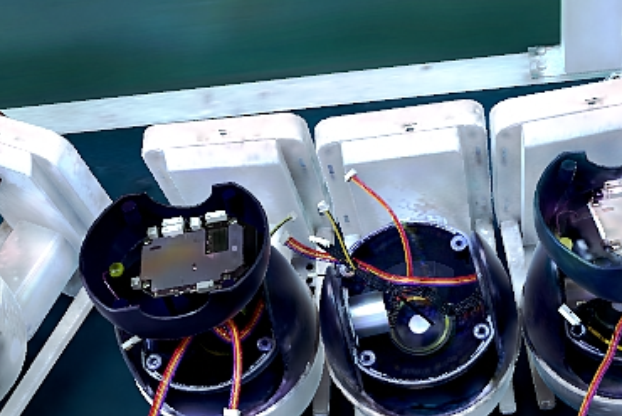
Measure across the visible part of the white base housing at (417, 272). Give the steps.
Physical span ≈ 9.9 cm
Opposite edges: (321, 289), (498, 258)
Span in the image = √((498 - 321)² + (289 - 258)²) = 180 px
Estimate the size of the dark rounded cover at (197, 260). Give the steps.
Physical span ≈ 10.6 cm
Opposite edges: (79, 274), (270, 252)
Span in the image = √((270 - 79)² + (274 - 252)²) = 192 px
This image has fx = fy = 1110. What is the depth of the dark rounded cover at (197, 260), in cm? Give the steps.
Depth = focal length · physical span / span in the image = 1110 · 10.6 / 192 = 61.3 cm
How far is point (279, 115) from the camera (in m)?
0.704
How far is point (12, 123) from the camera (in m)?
0.707
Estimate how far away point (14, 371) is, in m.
0.717
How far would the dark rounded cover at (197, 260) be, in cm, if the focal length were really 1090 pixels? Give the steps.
Depth = focal length · physical span / span in the image = 1090 · 10.6 / 192 = 60.2 cm
